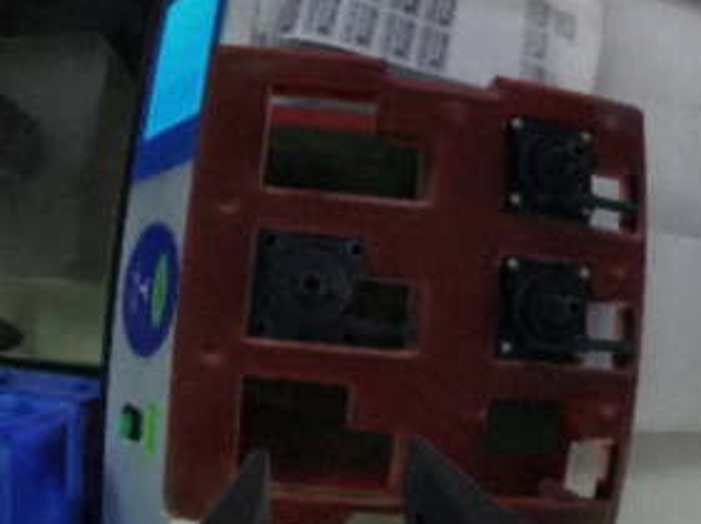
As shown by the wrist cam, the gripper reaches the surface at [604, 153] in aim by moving up.
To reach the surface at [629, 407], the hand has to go right.
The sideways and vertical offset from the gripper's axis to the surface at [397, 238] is 3 centimetres to the right and 0 centimetres up.
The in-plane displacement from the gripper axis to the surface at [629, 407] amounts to 14 centimetres to the right and 6 centimetres down.
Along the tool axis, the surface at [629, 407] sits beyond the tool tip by 9 centimetres.
